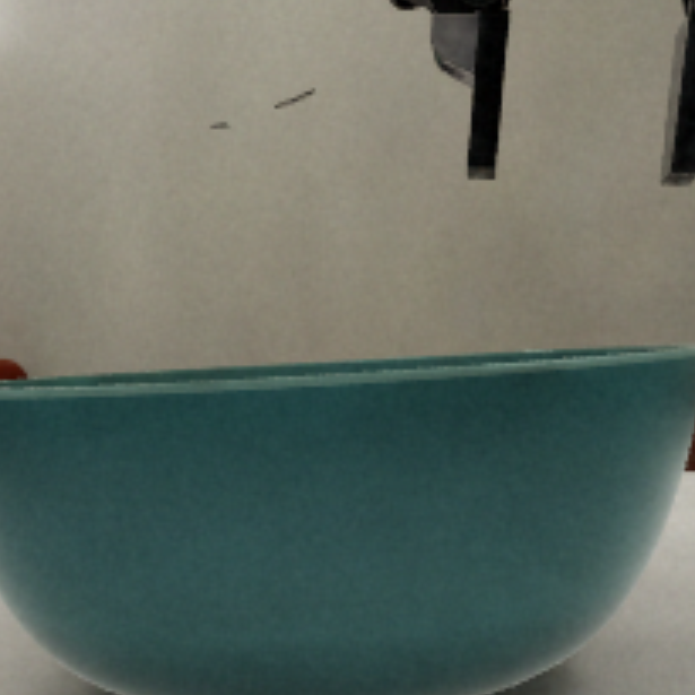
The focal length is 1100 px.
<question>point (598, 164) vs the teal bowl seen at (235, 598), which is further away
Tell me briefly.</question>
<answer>I think point (598, 164).</answer>
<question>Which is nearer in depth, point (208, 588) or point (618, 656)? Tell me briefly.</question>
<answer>Point (208, 588).</answer>
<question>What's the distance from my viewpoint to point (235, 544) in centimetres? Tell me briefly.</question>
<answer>The camera is 17.5 cm from point (235, 544).</answer>
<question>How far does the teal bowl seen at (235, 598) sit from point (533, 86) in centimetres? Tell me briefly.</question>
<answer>About 137.0 cm.</answer>
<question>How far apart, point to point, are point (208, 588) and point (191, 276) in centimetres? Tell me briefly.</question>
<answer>Around 202.8 cm.</answer>
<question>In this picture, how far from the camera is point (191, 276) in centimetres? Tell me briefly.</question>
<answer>Its depth is about 218.0 cm.</answer>
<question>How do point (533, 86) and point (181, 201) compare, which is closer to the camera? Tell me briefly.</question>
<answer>It looks like point (533, 86) is nearer.</answer>
